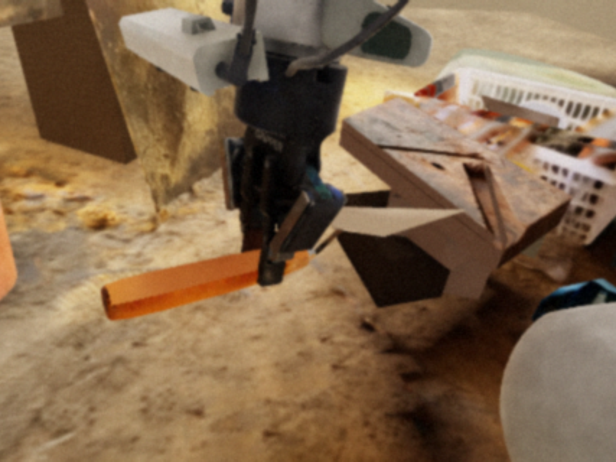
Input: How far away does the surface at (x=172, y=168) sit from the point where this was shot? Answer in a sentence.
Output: The distance between the lens and the surface at (x=172, y=168) is 87.0cm.
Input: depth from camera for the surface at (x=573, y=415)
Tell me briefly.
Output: The camera depth at the surface at (x=573, y=415) is 17.2cm.
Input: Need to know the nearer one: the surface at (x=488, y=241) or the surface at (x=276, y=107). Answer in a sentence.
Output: In this photo, of the surface at (x=488, y=241) and the surface at (x=276, y=107), the one closer to the camera is the surface at (x=276, y=107).
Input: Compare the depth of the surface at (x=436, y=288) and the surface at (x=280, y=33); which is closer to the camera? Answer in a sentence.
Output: Between the surface at (x=436, y=288) and the surface at (x=280, y=33), the one closer to the camera is the surface at (x=280, y=33).
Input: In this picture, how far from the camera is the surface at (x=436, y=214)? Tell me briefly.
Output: The depth of the surface at (x=436, y=214) is 47.7cm.
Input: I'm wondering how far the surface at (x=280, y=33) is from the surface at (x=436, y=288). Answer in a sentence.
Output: The segment joining the surface at (x=436, y=288) and the surface at (x=280, y=33) has a length of 55.9cm.
